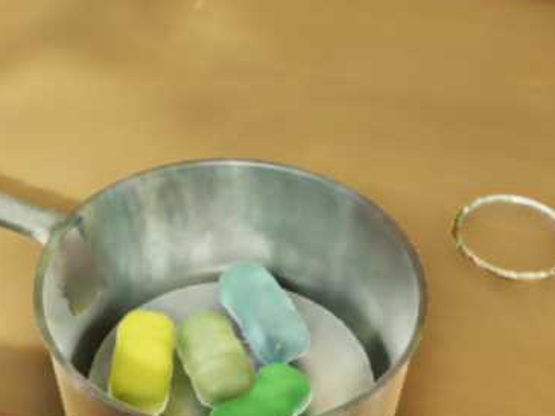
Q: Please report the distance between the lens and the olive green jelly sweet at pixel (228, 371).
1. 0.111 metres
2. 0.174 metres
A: 2
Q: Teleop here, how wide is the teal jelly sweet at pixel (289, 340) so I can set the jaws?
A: 0.011 metres.
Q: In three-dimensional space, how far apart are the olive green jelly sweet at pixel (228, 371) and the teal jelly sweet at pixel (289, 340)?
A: 0.015 metres.
